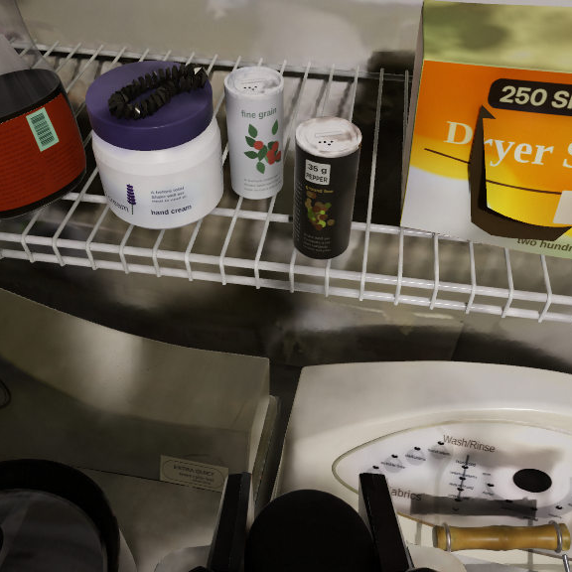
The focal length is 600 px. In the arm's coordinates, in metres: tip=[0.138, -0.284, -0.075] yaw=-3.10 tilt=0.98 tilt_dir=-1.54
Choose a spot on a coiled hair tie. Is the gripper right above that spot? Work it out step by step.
Coiled hair tie: at (118, 97)
Spot straight below the gripper: (304, 533)
Gap right in the picture ≈ -0.116 m
Gap up in the picture ≈ 0.285 m
Picture right, in the arm's axes = (cos(yaw), sin(yaw)) = (cos(-3.10), sin(-3.10)) = (-0.999, -0.042)
Picture up, in the arm's axes = (-sin(yaw), cos(yaw)) = (0.042, -0.999)
Move = gap right * picture right + gap up * picture up = -0.116 * (-0.999, -0.042) + 0.285 * (0.042, -0.999) = (0.128, -0.280) m
Goal = tip + move = (0.138, -0.284) + (0.128, -0.280) = (0.266, -0.564) m
Distance to move = sqrt(0.128^2 + (-0.280)^2) = 0.308 m
Lined up (within 0.02 m)? 0.308 >= 0.02, so no
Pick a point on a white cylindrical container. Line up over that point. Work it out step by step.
White cylindrical container: at (254, 122)
Spot straight below the gripper: (304, 533)
Gap right in the picture ≈ -0.030 m
Gap up in the picture ≈ 0.296 m
Picture right, in the arm's axes = (cos(yaw), sin(yaw)) = (cos(-3.10), sin(-3.10)) = (-0.999, -0.042)
Picture up, in the arm's axes = (-sin(yaw), cos(yaw)) = (0.042, -0.999)
Move = gap right * picture right + gap up * picture up = -0.030 * (-0.999, -0.042) + 0.296 * (0.042, -0.999) = (0.042, -0.294) m
Goal = tip + move = (0.138, -0.284) + (0.042, -0.294) = (0.180, -0.578) m
Distance to move = sqrt(0.042^2 + (-0.294)^2) = 0.297 m
Lined up to begin with (within 0.02 m)? 0.297 >= 0.02, so no
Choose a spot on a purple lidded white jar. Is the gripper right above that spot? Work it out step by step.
Purple lidded white jar: at (173, 201)
Spot straight below the gripper: (304, 533)
Gap right in the picture ≈ -0.087 m
Gap up in the picture ≈ 0.262 m
Picture right, in the arm's axes = (cos(yaw), sin(yaw)) = (cos(-3.10), sin(-3.10)) = (-0.999, -0.042)
Picture up, in the arm's axes = (-sin(yaw), cos(yaw)) = (0.042, -0.999)
Move = gap right * picture right + gap up * picture up = -0.087 * (-0.999, -0.042) + 0.262 * (0.042, -0.999) = (0.098, -0.258) m
Goal = tip + move = (0.138, -0.284) + (0.098, -0.258) = (0.236, -0.542) m
Distance to move = sqrt(0.098^2 + (-0.258)^2) = 0.276 m
Lined up (within 0.02 m)? 0.276 >= 0.02, so no
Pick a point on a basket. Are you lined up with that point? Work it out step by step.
Basket: at (502, 539)
Spot straight below the gripper: (304, 533)
Gap right in the picture ≈ 0.166 m
Gap up in the picture ≈ 0.101 m
Picture right, in the arm's axes = (cos(yaw), sin(yaw)) = (cos(-3.10), sin(-3.10)) = (-0.999, -0.042)
Picture up, in the arm's axes = (-sin(yaw), cos(yaw)) = (0.042, -0.999)
Move = gap right * picture right + gap up * picture up = 0.166 * (-0.999, -0.042) + 0.101 * (0.042, -0.999) = (-0.162, -0.108) m
Goal = tip + move = (0.138, -0.284) + (-0.162, -0.108) = (-0.024, -0.392) m
Distance to move = sqrt((-0.162)^2 + (-0.108)^2) = 0.195 m
Lined up (within 0.02 m)? 0.195 >= 0.02, so no
